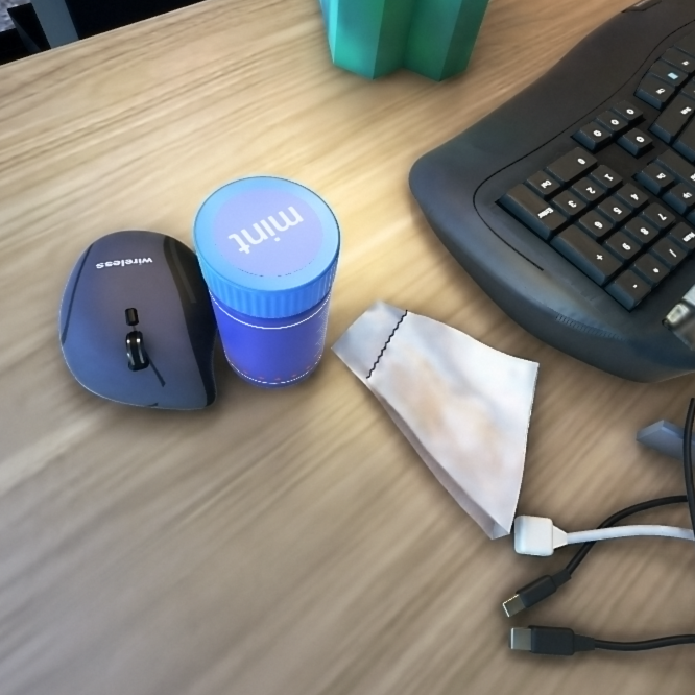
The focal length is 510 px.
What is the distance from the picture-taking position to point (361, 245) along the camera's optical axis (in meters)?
0.32

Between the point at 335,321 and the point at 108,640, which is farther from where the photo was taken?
the point at 335,321

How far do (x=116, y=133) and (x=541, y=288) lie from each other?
27.0 cm

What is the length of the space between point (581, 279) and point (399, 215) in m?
0.12

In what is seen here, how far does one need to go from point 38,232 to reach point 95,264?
0.225ft

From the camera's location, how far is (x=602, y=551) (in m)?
0.25

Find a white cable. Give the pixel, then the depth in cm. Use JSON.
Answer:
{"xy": [549, 535], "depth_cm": 24.1}

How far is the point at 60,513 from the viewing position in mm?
237

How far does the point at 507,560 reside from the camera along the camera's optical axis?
0.800 ft

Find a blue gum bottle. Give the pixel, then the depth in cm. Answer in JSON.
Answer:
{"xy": [262, 224], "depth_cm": 19.8}

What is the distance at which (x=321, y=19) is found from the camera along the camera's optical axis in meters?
0.41

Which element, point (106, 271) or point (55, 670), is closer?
point (55, 670)

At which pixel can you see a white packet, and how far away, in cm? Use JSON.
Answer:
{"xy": [476, 426], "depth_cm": 26.1}

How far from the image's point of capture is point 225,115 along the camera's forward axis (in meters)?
0.35

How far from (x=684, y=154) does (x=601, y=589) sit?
281mm

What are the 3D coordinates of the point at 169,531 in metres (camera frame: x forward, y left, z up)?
(0.237, 0.079, -0.084)

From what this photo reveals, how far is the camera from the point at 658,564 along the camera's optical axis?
0.819 feet

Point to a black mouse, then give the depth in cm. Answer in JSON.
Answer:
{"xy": [119, 283], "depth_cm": 25.2}

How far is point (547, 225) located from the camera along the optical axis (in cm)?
28.4

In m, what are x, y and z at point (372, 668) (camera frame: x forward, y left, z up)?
(0.219, -0.012, -0.142)

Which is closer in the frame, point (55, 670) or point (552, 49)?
point (55, 670)
